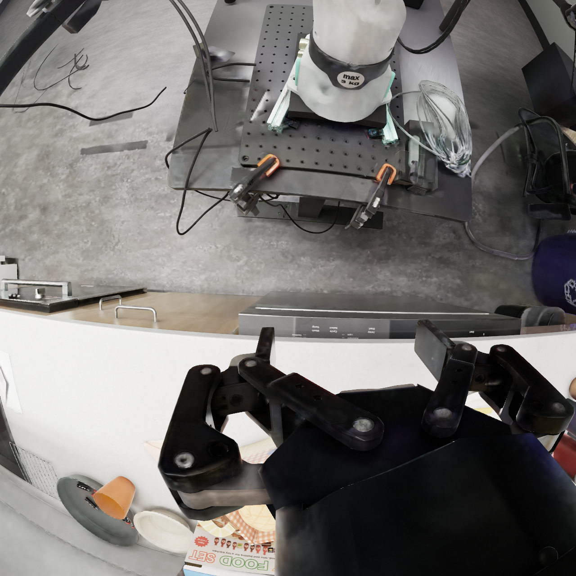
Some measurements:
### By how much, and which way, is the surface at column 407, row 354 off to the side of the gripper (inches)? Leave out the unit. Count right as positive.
6.1

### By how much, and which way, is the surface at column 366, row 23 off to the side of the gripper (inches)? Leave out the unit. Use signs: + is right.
1.8

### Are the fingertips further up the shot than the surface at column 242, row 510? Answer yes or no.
Yes

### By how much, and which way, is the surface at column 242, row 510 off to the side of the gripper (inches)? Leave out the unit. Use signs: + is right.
-4.2

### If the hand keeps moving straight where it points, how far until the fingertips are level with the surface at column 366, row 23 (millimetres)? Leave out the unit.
110

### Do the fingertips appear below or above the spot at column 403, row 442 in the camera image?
Above

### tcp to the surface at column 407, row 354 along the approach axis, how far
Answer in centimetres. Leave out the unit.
21.4

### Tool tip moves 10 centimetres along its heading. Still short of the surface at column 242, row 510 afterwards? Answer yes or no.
No

